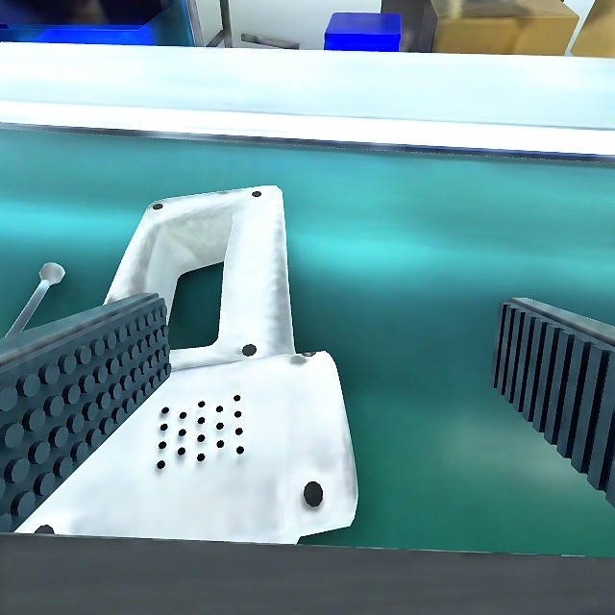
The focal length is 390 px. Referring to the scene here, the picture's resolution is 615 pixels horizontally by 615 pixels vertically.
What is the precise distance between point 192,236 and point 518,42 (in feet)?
5.508

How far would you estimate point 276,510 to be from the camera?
0.117 metres

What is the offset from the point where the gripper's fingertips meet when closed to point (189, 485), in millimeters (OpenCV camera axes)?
(-42, 49, 5)

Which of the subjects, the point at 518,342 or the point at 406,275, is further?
the point at 406,275

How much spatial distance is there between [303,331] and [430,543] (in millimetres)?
116

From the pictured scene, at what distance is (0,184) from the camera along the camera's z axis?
0.323 meters

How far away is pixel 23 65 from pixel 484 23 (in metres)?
1.465

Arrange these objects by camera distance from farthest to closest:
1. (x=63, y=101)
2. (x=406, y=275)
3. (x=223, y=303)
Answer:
(x=63, y=101) > (x=406, y=275) > (x=223, y=303)

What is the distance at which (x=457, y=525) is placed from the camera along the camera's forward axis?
0.156 m

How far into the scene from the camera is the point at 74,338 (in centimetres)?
6.4

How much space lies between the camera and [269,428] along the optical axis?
5.07 inches

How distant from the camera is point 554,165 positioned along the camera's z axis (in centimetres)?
32.1

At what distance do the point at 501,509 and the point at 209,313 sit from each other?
0.573 feet

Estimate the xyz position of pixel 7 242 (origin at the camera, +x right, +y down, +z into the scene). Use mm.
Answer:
(-214, -46, 275)

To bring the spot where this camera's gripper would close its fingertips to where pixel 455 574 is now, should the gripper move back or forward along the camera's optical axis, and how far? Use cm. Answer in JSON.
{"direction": "back", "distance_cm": 9.3}

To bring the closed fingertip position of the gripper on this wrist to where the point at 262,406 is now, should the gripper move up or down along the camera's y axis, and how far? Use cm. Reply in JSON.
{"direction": "down", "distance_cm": 2.9}

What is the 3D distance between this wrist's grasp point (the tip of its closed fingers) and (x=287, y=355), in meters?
0.048

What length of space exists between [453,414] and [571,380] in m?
0.127

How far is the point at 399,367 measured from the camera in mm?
203

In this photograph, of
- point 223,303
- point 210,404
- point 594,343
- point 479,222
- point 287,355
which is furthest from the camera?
point 479,222

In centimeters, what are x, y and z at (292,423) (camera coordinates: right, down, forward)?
(-0.5, 4.0, 13.2)

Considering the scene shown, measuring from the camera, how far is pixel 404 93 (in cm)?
42.0

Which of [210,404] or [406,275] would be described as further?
[406,275]

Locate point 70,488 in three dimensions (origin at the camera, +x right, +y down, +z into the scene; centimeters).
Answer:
(-7.3, 5.6, 11.8)

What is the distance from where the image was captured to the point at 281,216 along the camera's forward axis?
8.81 inches

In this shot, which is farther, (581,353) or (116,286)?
(116,286)

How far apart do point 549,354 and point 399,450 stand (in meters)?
0.116
